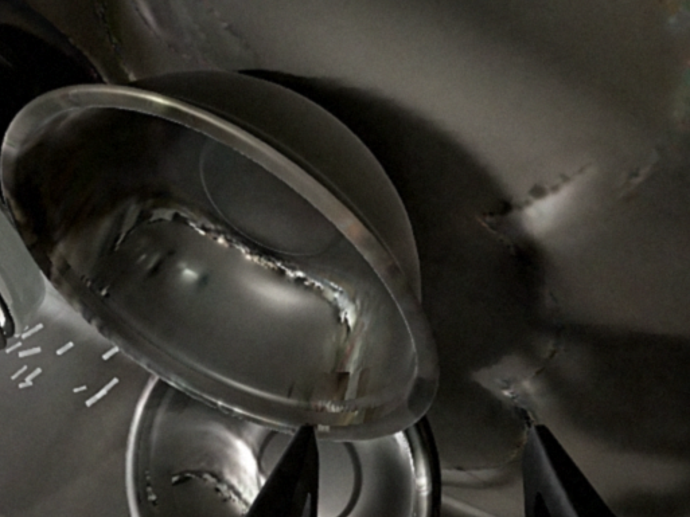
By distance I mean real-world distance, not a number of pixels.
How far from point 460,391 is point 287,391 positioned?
83 mm

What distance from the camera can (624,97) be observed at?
114 mm

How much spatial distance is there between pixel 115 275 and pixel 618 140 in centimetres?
18.6

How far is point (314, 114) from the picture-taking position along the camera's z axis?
129mm

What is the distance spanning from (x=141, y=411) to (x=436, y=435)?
0.159 meters

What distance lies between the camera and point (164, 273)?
0.220 meters

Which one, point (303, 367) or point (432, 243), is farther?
point (303, 367)

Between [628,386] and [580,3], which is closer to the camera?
[580,3]

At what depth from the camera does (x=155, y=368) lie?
0.701 ft

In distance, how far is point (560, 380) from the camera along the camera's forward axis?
0.666 ft

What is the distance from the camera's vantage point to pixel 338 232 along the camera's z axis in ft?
0.621

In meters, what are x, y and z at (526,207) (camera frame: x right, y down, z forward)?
(0.053, -0.016, 0.151)

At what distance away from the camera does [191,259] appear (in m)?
0.223

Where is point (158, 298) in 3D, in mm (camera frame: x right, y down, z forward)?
(-79, 15, 218)

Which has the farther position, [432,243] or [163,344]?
[163,344]

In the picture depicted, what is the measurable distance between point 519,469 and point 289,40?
0.827 feet

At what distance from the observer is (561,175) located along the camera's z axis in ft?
0.454
